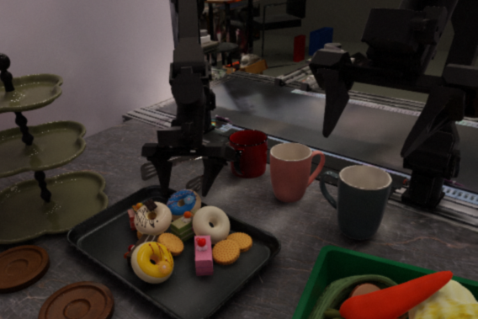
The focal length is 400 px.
true width of the grey blue mug near 370,193: 11.3 centimeters
